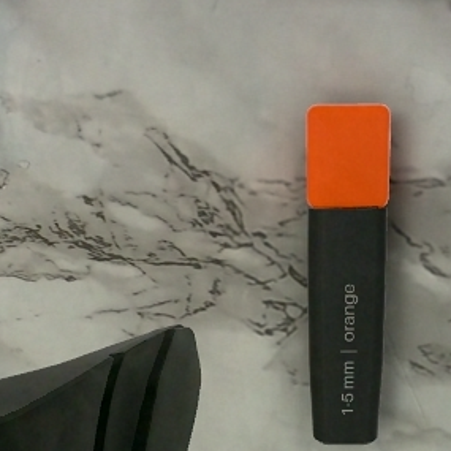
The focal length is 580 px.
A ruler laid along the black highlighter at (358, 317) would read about 2.9 in.
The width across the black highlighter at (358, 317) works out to 0.9 in.
